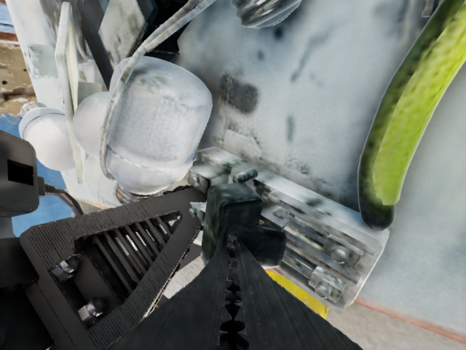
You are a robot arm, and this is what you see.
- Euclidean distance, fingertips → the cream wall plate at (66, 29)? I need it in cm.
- 15.4 cm
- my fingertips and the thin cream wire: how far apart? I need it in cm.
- 9.6 cm
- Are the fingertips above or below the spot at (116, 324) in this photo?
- Above
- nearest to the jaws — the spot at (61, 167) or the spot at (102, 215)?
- The spot at (102, 215)
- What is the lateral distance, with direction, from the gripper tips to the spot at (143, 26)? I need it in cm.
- Left 4.2 cm
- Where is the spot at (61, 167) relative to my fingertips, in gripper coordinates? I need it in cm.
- Left 17.1 cm, down 1.6 cm, forward 15.3 cm
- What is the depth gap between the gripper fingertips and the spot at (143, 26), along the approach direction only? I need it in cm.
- 5.7 cm
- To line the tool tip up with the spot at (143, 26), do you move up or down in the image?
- Up
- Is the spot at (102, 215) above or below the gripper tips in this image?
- Above
